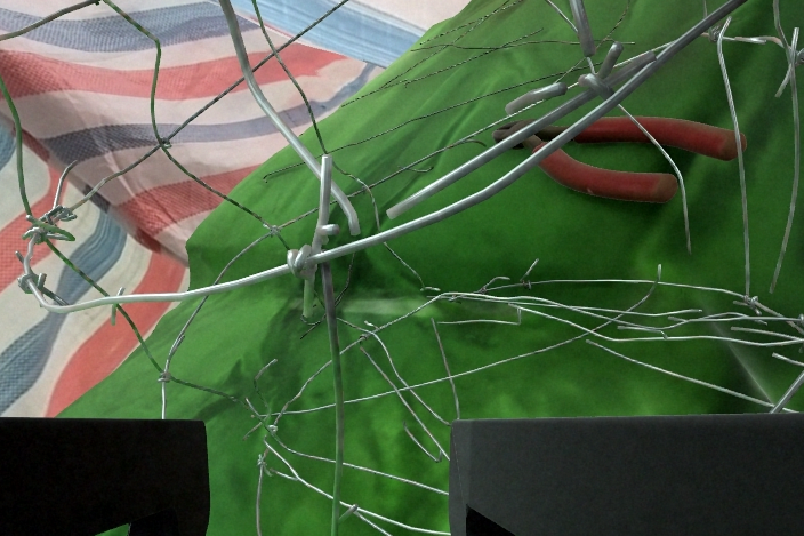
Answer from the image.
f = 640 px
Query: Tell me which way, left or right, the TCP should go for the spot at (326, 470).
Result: Left
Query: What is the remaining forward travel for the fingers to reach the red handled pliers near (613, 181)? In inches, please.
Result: 9.4 inches
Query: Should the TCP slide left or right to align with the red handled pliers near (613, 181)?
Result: Right
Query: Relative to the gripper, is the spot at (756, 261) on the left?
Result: No
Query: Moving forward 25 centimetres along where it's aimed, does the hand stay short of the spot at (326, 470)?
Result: No
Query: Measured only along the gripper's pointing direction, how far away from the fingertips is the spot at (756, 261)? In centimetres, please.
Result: 26.4 centimetres
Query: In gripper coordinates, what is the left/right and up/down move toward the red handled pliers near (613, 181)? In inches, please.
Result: Right: 5.0 inches, up: 1.5 inches
